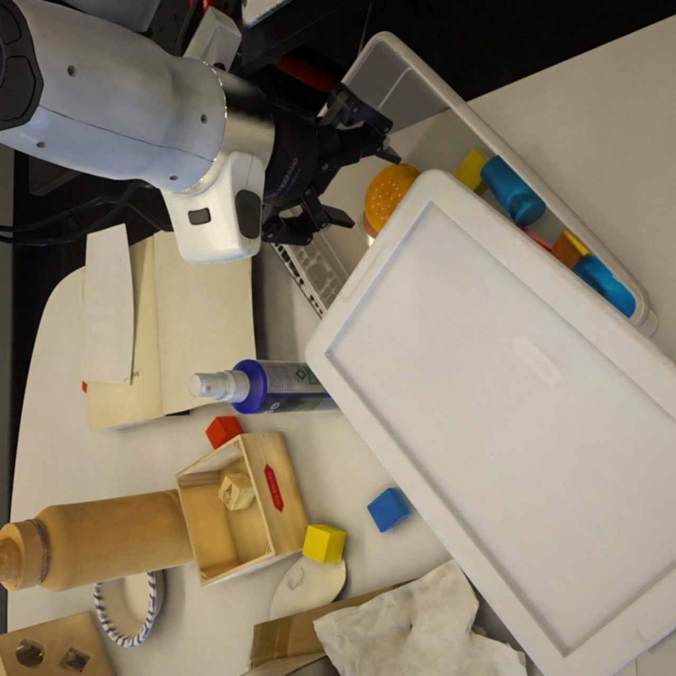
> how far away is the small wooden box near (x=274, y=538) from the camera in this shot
698 mm.
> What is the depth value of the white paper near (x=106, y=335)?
959 mm.
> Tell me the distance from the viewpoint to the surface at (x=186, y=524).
810 mm.
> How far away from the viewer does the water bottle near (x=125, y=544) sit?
748 mm.
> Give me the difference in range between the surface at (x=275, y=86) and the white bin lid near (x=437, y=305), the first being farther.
359 mm.
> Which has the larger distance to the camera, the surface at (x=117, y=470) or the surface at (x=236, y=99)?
The surface at (x=117, y=470).
